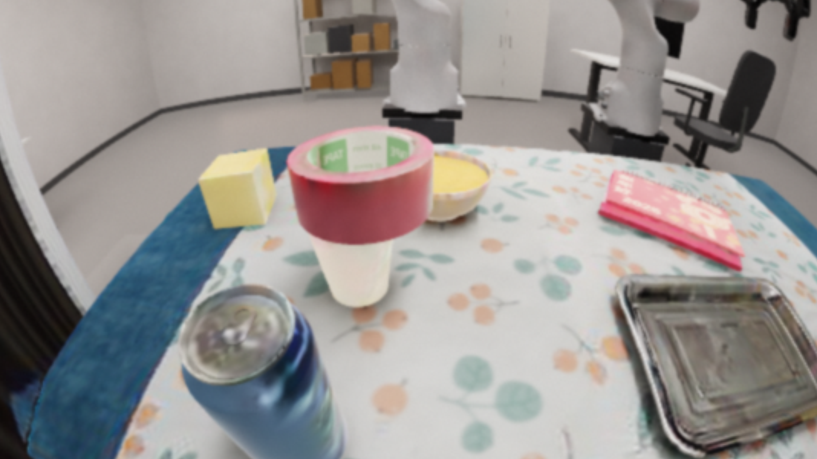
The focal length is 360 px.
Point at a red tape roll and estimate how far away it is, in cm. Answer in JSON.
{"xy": [361, 187], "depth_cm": 20.9}
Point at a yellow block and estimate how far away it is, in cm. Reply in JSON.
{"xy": [237, 204], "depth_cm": 38.3}
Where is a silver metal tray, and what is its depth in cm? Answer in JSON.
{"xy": [725, 395], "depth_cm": 20.2}
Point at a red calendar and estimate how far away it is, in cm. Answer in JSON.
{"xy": [695, 218], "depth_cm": 39.6}
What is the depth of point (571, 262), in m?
0.35
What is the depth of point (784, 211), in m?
0.46
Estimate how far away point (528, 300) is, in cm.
30.5
